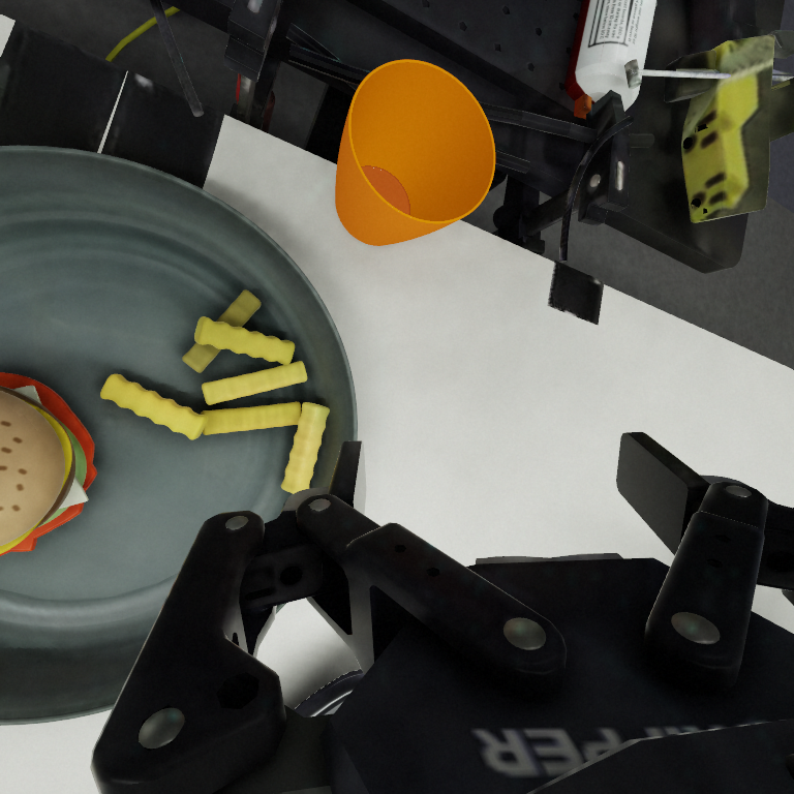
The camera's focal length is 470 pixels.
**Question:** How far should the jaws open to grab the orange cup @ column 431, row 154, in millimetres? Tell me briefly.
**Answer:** Somewhere near 80 millimetres.

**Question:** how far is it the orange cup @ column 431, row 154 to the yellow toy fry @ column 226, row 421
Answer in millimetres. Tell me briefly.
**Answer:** Estimated: 192 millimetres.

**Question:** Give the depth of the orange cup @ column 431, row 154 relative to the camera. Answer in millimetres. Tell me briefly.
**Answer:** About 275 millimetres from the camera.

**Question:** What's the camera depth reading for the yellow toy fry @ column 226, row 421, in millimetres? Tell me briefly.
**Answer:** 249 millimetres or so.

